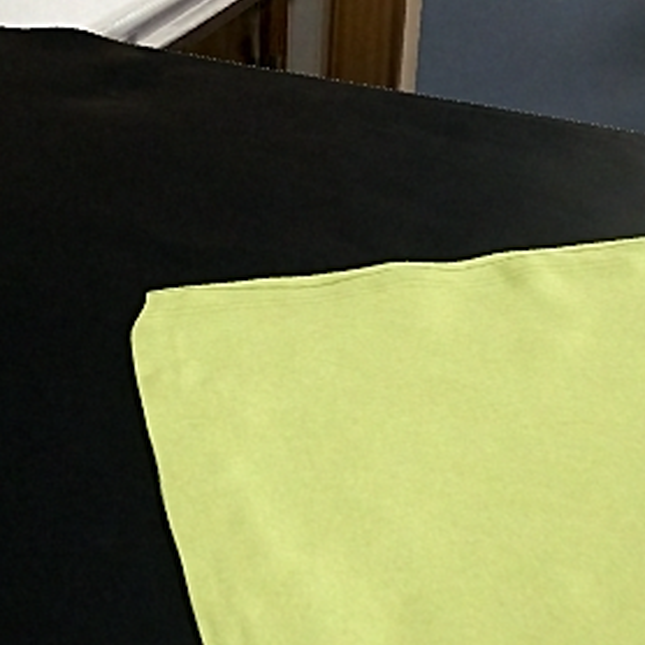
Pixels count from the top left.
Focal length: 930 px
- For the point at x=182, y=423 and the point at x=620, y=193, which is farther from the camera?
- The point at x=620, y=193
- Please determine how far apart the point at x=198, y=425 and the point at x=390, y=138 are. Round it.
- 10 in
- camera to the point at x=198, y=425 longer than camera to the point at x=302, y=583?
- Yes
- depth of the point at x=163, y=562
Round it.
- 11 in
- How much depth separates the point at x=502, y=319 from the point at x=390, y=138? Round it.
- 6 in
